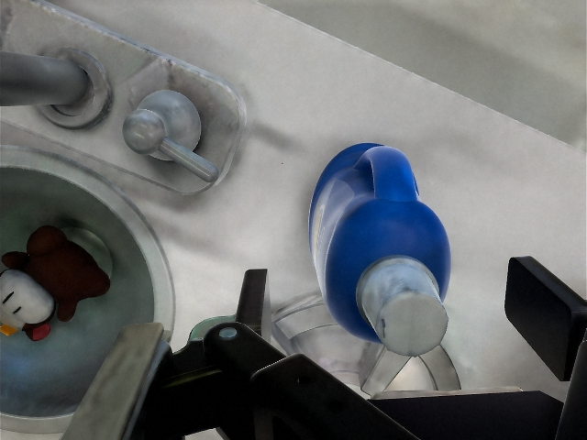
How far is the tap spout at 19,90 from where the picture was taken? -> Close to 6.7 inches.
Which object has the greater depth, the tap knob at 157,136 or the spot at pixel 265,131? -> Farther: the spot at pixel 265,131
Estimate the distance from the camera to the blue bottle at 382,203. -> 6.2 inches from the camera.
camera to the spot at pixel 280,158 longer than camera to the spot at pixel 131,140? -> Yes
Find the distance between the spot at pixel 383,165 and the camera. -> Roughly 6.6 inches from the viewpoint.
